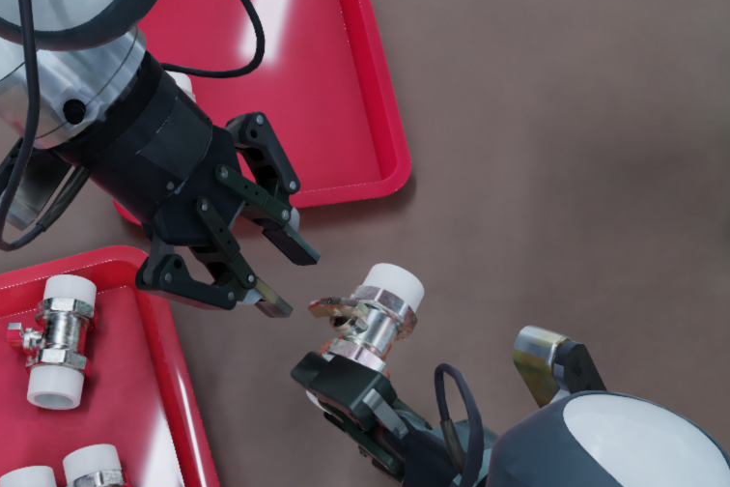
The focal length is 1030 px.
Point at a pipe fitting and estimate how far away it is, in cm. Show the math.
Location: (61, 322)
Edge pixels: (41, 406), (59, 275)
Size in pixels = √((59 - 41)² + (406 - 275)²) = 132 px
Real size ≈ 10.6 cm
Distance from the camera = focal length × real size / size in pixels = 1030 × 10.6 / 132 = 82.7 cm
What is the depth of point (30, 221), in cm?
61.7
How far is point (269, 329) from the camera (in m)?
0.877
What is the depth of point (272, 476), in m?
0.817
